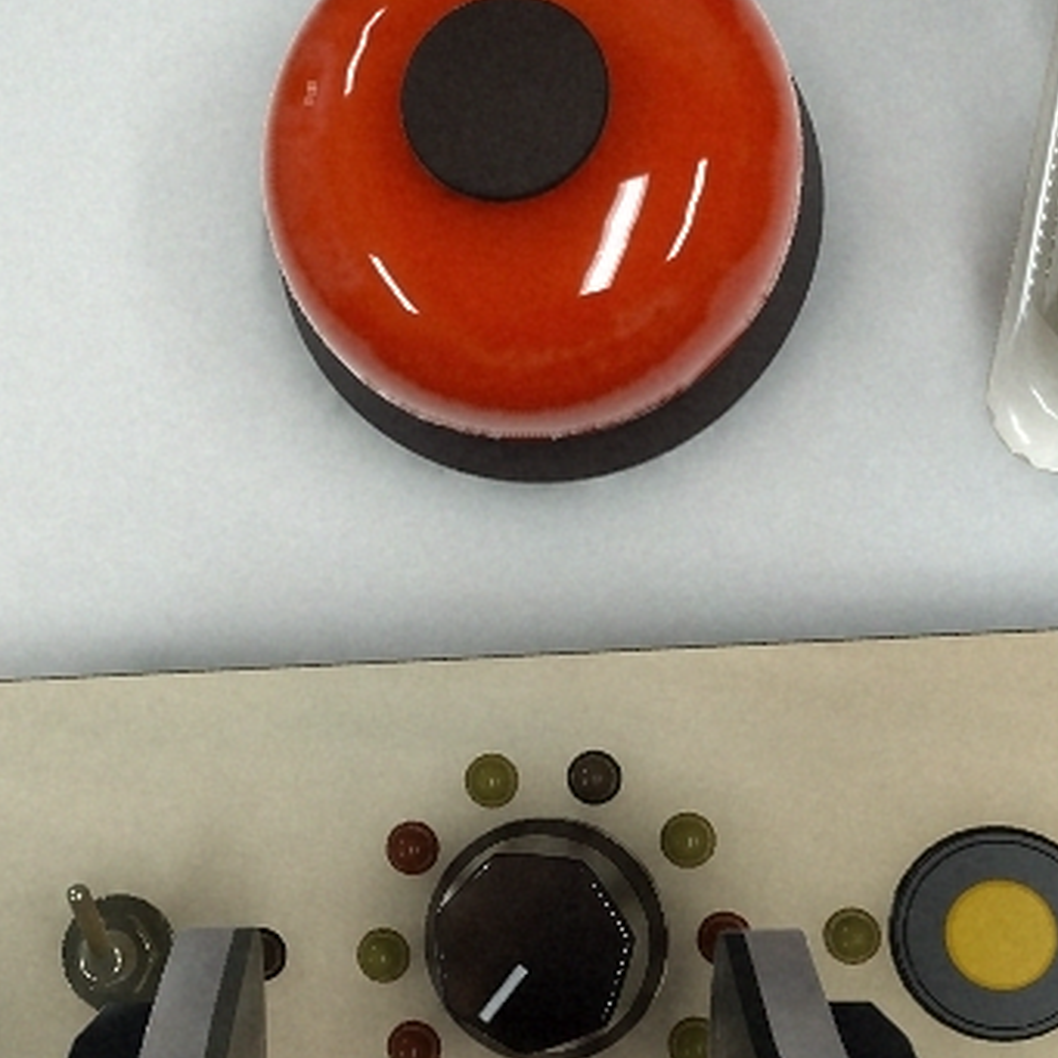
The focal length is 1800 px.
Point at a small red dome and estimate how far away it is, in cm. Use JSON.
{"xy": [457, 144], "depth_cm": 19.6}
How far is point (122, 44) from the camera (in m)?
0.25
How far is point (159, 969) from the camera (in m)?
0.21
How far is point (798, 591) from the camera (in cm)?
23.0
